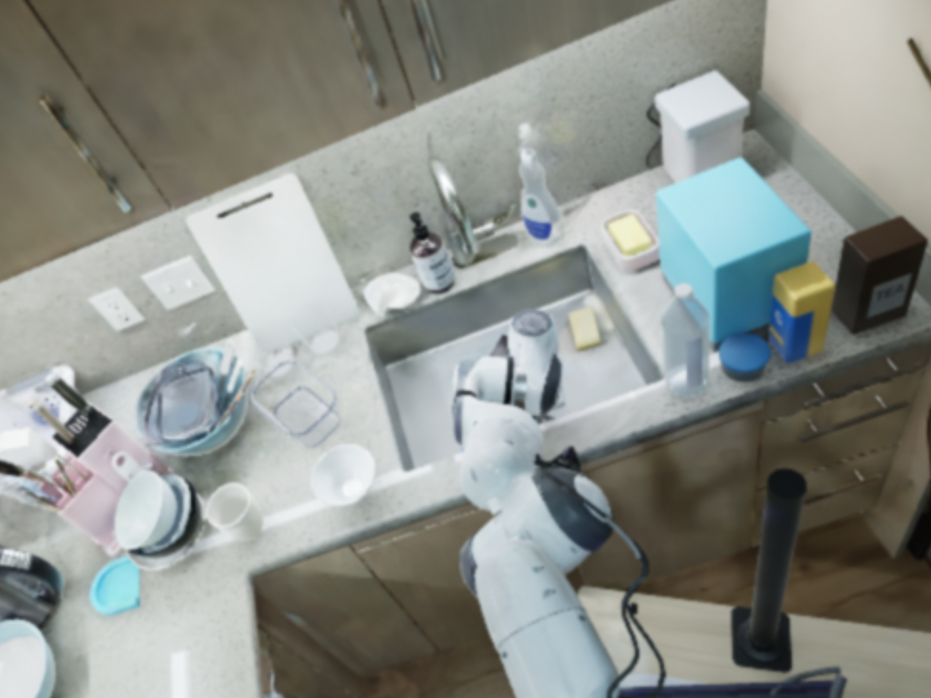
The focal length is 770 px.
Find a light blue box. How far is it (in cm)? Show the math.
Position in the image: (712, 241)
Endpoints: (683, 179), (772, 305)
Span in the image = √((772 − 683)² + (305 − 179)²) = 154 px
True span ≈ 26.8 cm
Distance from the camera = focal length × true span ÷ span in the image = 770 × 26.8 ÷ 154 = 134.0 cm
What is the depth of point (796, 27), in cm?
143.9
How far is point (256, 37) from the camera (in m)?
1.038
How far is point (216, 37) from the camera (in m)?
1.027
